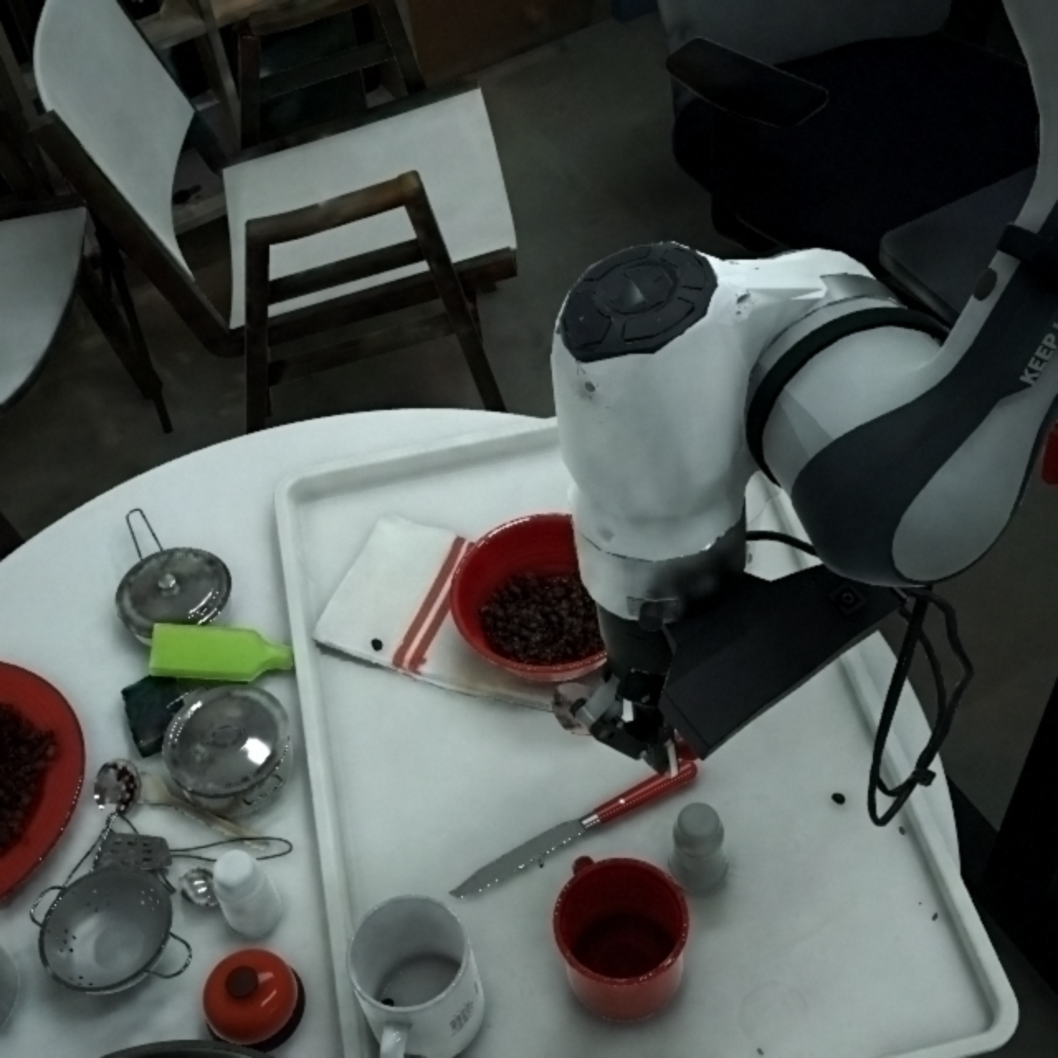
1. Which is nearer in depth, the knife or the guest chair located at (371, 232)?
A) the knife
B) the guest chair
A)
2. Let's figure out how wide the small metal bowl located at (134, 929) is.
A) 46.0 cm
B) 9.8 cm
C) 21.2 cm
B)
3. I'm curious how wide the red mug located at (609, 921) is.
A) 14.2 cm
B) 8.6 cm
B)
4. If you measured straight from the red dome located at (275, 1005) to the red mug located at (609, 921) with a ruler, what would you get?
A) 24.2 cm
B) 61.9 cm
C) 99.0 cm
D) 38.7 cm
A)
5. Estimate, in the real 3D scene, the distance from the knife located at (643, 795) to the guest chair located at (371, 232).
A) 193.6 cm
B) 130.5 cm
B)
